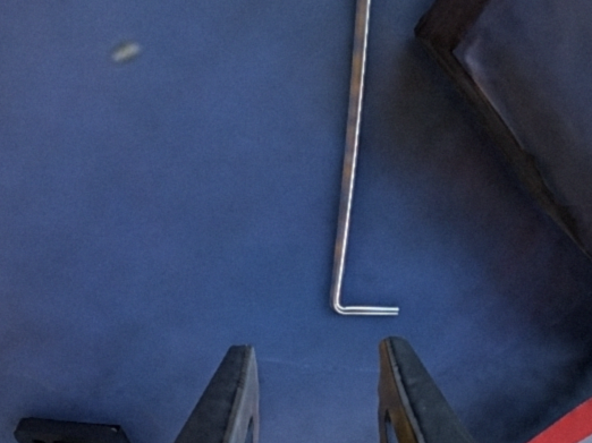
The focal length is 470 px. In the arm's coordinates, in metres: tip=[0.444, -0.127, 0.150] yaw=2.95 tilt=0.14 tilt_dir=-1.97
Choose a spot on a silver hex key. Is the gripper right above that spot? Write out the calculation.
Silver hex key: at (363, 2)
Spot straight below the gripper: (303, 196)
Error right in the image ≈ 0.020 m
Error up in the image ≈ 0.068 m
Image right, in the arm's axes = (cos(yaw), sin(yaw)) = (cos(2.95), sin(2.95)) = (-0.982, 0.190)
Image up, in the arm's axes = (-sin(yaw), cos(yaw)) = (-0.190, -0.982)
Move = error right × image right + error up × image up = 0.020 × (-0.982, 0.190) + 0.068 × (-0.190, -0.982) = (-0.033, -0.063) m
New position = tip + move = (0.444, -0.127) + (-0.033, -0.063) = (0.411, -0.190) m
Length of the move = √((-0.033)² + (-0.063)²) = 0.071 m
Lined up (within 0.02 m)? 0.071 ≥ 0.02, so no
